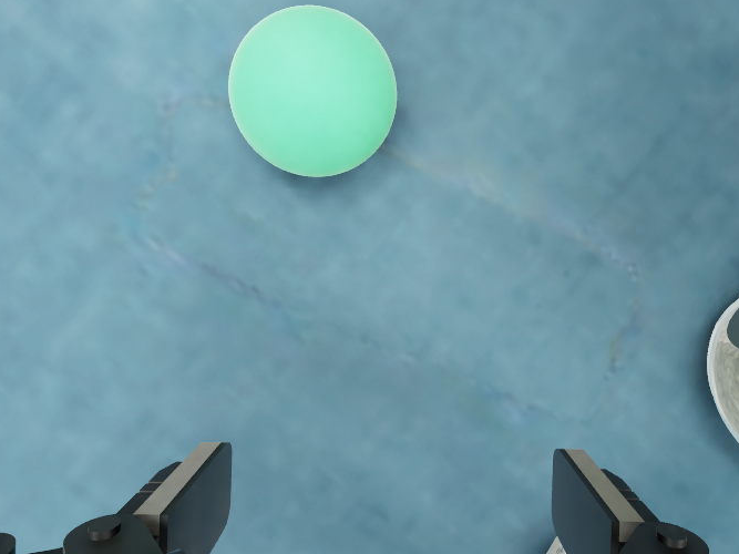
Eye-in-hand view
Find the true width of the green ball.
Approximately 60 mm.

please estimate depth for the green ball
169 mm.

